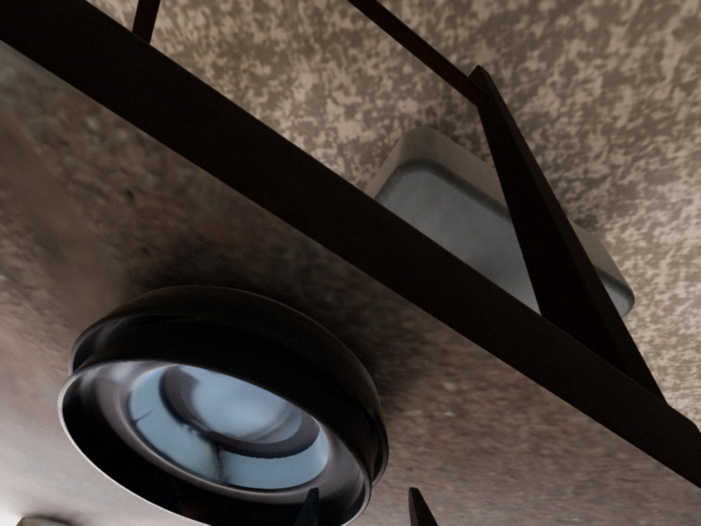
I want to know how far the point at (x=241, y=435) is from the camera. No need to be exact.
The point at (x=241, y=435) is at a depth of 6in.
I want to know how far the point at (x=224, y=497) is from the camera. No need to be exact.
The point at (x=224, y=497) is at a depth of 6in.
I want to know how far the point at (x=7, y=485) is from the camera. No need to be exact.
The point at (x=7, y=485) is at a depth of 11in.
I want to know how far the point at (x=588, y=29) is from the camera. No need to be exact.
The point at (x=588, y=29) is at a depth of 28in.
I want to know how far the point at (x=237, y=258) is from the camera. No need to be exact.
The point at (x=237, y=258) is at a depth of 4in.
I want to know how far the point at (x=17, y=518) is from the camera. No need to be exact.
The point at (x=17, y=518) is at a depth of 14in.
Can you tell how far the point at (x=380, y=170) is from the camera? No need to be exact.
In camera coordinates, the point at (x=380, y=170) has a depth of 33in.
